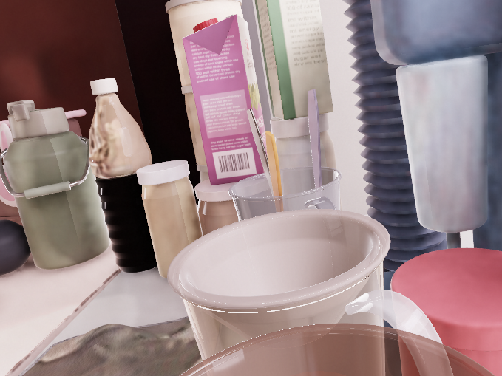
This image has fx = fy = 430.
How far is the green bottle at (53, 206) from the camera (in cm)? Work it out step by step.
Actual size: about 18.9 cm
Opposite edges: (39, 136), (67, 267)
Size in pixels = sqrt((67 - 39)^2 + (267 - 136)^2) = 134 px
Distance = focal length * actual size / size in pixels = 430 * 18.9 / 134 = 60.6 cm
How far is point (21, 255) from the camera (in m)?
0.632
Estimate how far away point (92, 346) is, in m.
0.392
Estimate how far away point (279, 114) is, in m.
0.485
